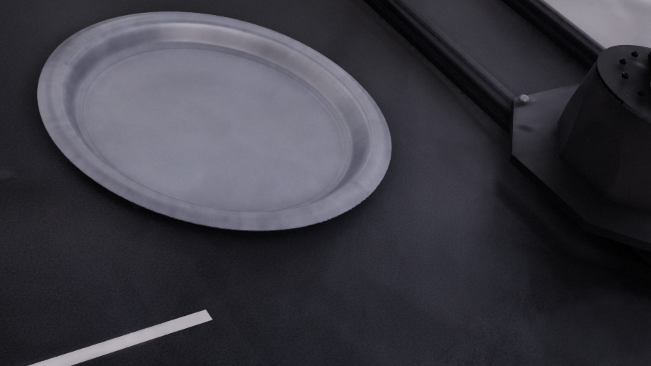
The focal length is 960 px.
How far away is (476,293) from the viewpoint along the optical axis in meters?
0.655

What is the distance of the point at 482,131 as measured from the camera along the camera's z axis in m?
0.813

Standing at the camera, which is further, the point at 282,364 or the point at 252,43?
the point at 252,43

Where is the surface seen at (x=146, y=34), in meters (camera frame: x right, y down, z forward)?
(-0.144, -0.119, 0.775)

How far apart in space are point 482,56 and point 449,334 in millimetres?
372

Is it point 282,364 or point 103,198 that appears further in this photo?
point 103,198

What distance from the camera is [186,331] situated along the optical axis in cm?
56.4

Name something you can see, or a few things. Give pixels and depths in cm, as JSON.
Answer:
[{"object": "light grey plate", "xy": [228, 99], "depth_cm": 75.1}]

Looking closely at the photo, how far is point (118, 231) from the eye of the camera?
61.2 centimetres

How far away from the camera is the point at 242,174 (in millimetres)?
685

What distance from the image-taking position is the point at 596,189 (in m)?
0.732

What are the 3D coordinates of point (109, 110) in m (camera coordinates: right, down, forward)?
(-0.158, -0.053, 0.702)

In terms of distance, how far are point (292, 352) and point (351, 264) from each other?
93 millimetres

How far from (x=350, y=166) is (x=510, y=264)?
13.7 centimetres

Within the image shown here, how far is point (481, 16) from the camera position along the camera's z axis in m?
0.975

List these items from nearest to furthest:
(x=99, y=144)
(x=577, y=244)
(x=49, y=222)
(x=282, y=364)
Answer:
(x=282, y=364) → (x=49, y=222) → (x=99, y=144) → (x=577, y=244)

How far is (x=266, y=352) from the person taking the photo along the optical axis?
0.567 m

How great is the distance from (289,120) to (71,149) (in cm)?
18.4
